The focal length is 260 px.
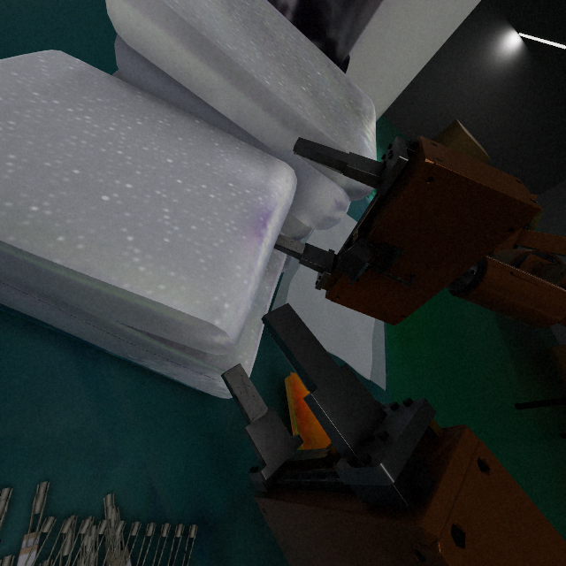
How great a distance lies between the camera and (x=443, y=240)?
19.7 cm

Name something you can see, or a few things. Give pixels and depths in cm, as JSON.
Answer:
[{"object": "wrapped package", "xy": [171, 186], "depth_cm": 20.5}]

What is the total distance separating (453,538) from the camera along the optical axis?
77mm

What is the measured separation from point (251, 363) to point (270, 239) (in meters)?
0.12

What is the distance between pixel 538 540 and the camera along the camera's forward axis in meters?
0.08

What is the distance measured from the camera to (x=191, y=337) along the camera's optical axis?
0.17m

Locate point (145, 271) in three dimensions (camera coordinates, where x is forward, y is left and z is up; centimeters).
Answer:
(15.3, 8.0, 0.6)

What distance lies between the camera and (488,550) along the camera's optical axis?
7.5 cm

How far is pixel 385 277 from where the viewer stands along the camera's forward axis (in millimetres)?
236

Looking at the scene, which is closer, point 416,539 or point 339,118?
point 416,539

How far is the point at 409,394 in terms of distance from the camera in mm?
1698

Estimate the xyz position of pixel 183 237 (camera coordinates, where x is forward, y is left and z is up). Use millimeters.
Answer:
(179, 68, 31)

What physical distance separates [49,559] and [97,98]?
0.38m

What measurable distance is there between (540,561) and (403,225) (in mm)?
173

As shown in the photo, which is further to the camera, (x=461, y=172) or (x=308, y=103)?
(x=308, y=103)

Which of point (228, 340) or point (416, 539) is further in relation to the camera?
point (228, 340)

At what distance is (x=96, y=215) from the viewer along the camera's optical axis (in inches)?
6.51

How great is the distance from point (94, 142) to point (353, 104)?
29.9 centimetres
